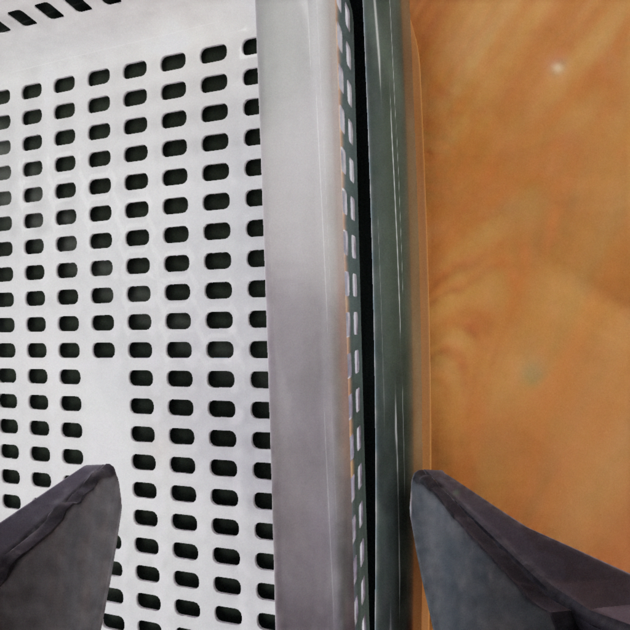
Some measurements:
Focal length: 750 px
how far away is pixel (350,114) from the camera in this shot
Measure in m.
Looks like 0.206 metres.

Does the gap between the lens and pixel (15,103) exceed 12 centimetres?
Yes.

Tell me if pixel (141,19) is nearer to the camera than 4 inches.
No.

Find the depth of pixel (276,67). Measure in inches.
About 4.6 inches.

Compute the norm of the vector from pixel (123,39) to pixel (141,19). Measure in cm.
The distance is about 1.1 centimetres.

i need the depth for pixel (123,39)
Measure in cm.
It's 25.5 centimetres away.

